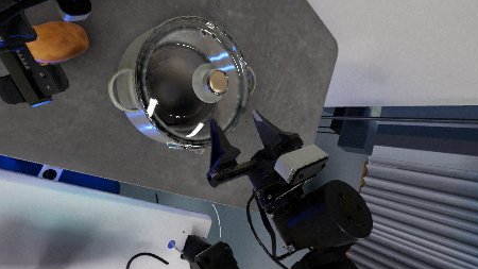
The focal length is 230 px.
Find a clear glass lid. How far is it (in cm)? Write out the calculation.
Position in the image: (191, 67)
Edges: (192, 15), (192, 146)
Span in the image = 146 - 15 = 131 px
True span ≈ 23.2 cm
Distance = focal length × true span / span in the image = 230 × 23.2 / 131 = 40.7 cm
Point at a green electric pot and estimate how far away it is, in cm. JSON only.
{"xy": [126, 62], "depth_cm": 38.8}
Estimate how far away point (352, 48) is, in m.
1.014
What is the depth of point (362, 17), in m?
0.839
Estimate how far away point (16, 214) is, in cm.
37.1
